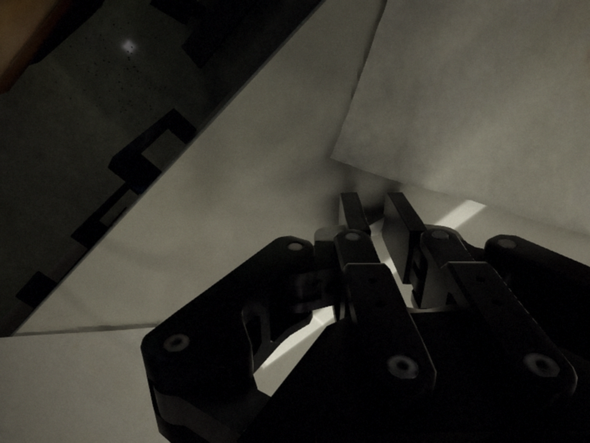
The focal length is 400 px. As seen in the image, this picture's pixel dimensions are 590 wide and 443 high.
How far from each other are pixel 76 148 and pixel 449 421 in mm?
1159

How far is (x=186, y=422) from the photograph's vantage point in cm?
8.5

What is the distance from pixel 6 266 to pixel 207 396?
1.41 meters

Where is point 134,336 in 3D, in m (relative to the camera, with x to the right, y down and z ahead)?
(-0.081, 0.058, 0.199)

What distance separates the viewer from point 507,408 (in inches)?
2.81

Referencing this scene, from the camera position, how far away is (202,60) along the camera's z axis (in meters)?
0.83

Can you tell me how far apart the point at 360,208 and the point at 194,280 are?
0.09 metres

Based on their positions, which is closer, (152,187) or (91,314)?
(152,187)

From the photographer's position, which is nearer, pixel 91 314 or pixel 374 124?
pixel 374 124

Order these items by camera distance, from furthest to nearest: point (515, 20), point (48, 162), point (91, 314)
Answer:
1. point (48, 162)
2. point (91, 314)
3. point (515, 20)

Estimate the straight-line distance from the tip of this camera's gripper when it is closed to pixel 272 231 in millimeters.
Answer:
43

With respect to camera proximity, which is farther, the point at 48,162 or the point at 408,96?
the point at 48,162

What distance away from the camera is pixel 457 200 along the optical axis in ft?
0.56

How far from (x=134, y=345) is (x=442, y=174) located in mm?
169

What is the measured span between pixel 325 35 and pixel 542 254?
0.10 meters

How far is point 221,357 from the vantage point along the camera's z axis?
0.08m

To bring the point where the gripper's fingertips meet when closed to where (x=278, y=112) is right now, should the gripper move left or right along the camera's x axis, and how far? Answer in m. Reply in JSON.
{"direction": "left", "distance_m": 0.038}

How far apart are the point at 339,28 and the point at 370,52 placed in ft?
0.04

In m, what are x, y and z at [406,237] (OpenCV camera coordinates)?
(0.038, 0.005, 0.138)

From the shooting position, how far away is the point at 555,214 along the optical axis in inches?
6.68

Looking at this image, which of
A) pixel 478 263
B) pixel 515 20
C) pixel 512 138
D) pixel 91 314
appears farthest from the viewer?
pixel 91 314

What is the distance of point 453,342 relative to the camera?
87mm

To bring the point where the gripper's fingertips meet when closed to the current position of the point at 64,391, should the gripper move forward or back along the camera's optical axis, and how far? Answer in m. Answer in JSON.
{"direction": "forward", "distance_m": 0.047}

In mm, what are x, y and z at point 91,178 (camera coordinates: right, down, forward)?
(-549, -117, 1073)

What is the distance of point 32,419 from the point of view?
0.23 metres

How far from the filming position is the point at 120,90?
972mm

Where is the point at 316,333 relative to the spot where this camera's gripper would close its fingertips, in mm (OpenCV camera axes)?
(-21, 60, 31)
